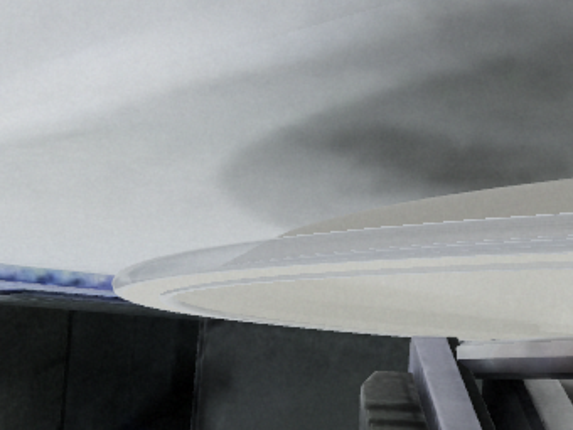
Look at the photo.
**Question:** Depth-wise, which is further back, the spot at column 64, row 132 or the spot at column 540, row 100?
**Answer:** spot at column 64, row 132

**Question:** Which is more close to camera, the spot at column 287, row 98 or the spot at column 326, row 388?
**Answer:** spot at column 287, row 98

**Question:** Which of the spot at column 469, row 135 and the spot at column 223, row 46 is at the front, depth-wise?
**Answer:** spot at column 223, row 46

